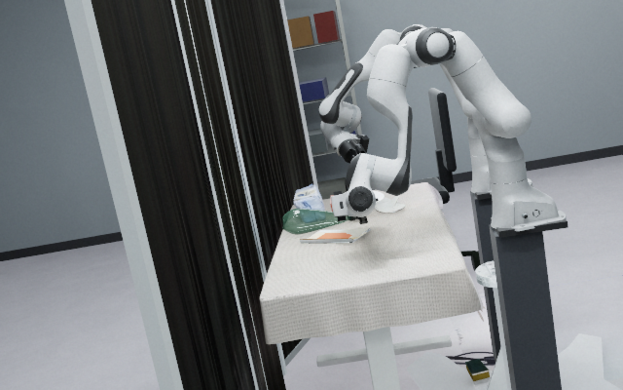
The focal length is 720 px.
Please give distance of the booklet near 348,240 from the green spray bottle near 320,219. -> 0.25 metres
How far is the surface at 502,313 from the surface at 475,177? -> 0.58 metres
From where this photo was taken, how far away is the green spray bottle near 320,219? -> 2.65 metres
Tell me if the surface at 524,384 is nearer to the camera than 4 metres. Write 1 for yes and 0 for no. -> 1
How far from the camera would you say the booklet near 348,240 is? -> 2.42 metres
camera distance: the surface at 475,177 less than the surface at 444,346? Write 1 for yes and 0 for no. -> 1
